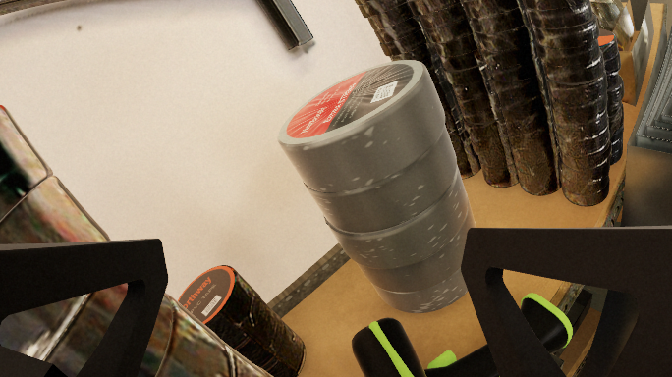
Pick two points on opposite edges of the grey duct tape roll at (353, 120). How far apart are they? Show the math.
Actual span: about 13.5 cm
Opposite edges: (291, 164), (437, 92)
Span in pixels = sqrt((437 - 291)^2 + (164 - 92)^2) = 163 px
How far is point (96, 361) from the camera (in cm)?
6.2
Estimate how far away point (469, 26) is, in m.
0.305
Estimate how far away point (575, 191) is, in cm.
32.5
